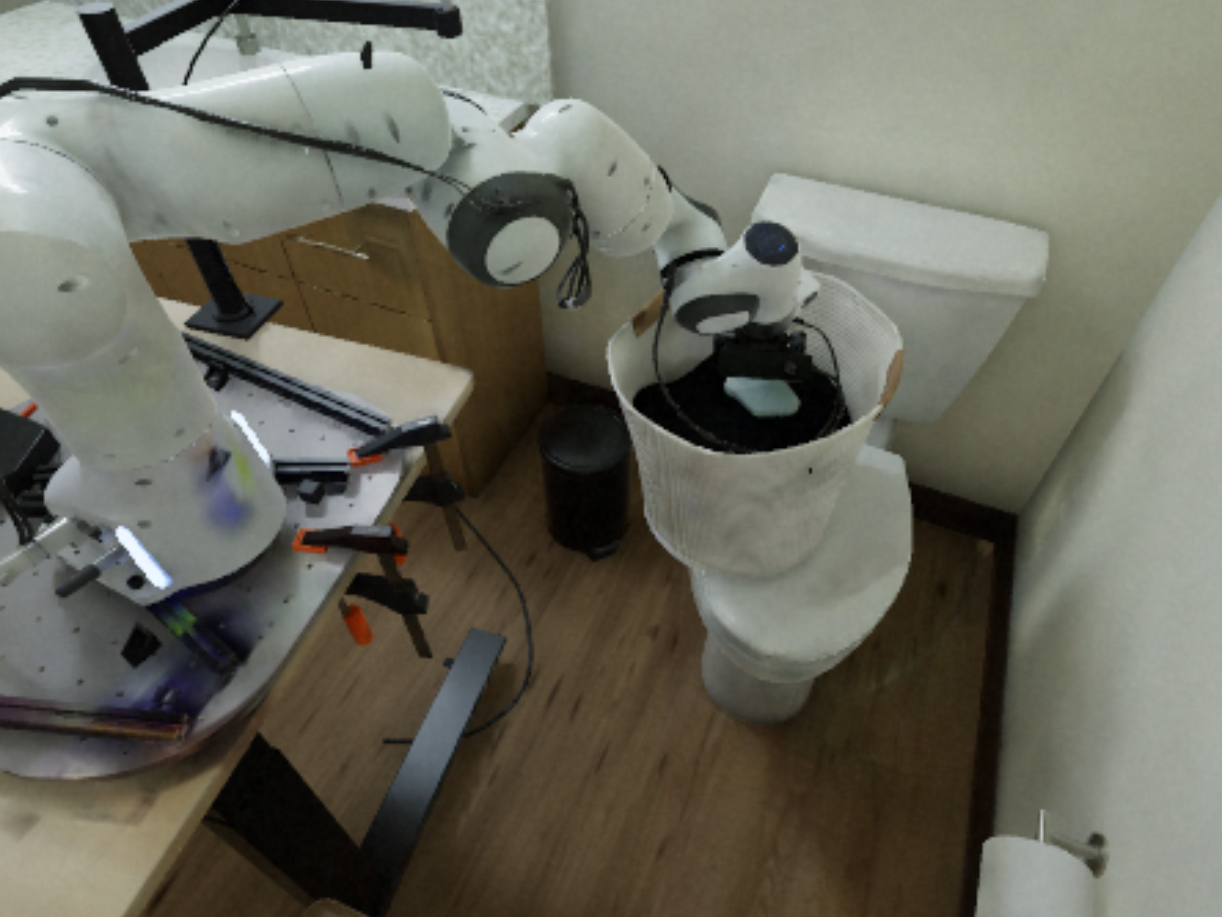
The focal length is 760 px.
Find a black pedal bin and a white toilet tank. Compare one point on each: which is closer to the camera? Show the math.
Black pedal bin: at (582, 499), depth ≈ 162.5 cm
White toilet tank: at (917, 240), depth ≈ 125.4 cm
Depths: 125.4 < 162.5
Answer: white toilet tank
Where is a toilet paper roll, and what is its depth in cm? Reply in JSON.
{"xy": [1027, 877], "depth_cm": 84.4}
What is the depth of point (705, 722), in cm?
149.1
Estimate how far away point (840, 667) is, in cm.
158.4
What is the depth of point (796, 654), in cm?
112.5
